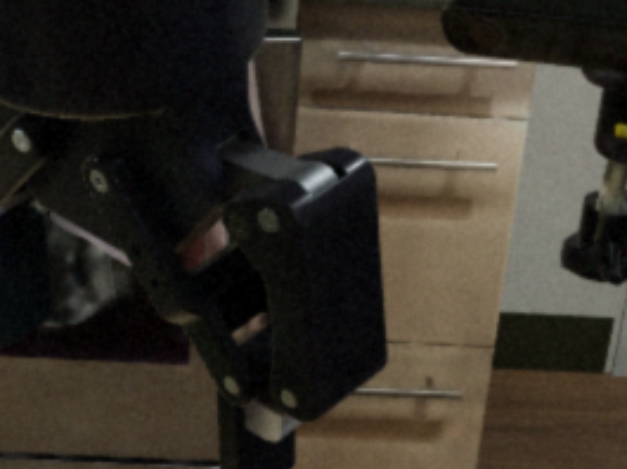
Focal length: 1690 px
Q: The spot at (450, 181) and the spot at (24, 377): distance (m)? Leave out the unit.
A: 0.53
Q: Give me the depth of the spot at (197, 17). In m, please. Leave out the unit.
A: 0.35
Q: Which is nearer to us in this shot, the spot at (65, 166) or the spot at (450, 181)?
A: spot at (65, 166)
